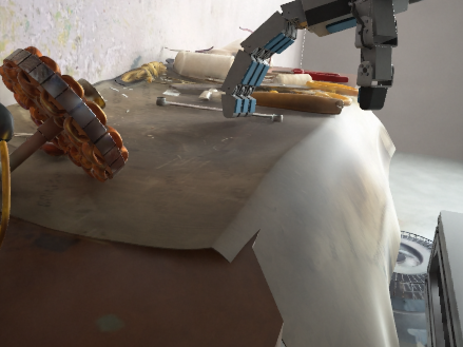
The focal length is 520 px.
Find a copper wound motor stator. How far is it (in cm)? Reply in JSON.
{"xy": [65, 100], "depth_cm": 37.4}
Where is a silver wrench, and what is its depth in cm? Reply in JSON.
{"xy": [160, 100], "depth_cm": 80.3}
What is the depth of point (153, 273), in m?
0.317
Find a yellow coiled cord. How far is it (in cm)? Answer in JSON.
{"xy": [133, 75], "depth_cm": 91.1}
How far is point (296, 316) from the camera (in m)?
0.340
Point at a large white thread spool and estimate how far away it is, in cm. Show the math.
Position in the image: (186, 62)
Opposite edges: (201, 81), (204, 53)
Size in pixels = sqrt((204 - 201)^2 + (81 - 53)^2) = 28 px
Physical size: about 5.3 cm
Distance from the camera = focal length * physical size / size in pixels = 520 * 5.3 / 28 = 98.4 cm
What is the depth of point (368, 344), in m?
0.387
